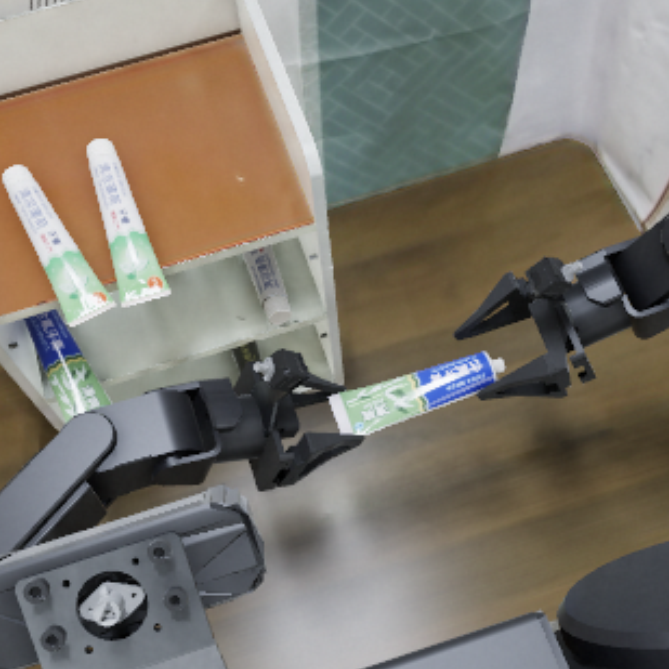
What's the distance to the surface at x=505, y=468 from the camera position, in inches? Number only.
39.3
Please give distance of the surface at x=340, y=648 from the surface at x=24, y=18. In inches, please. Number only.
27.1
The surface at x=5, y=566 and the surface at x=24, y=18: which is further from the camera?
surface at x=24, y=18
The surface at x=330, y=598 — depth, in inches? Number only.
36.7
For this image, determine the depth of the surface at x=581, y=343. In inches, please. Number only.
30.5
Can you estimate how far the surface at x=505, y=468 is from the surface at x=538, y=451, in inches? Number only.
1.7
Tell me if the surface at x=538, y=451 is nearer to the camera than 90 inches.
Yes.
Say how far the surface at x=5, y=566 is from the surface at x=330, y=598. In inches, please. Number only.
28.3
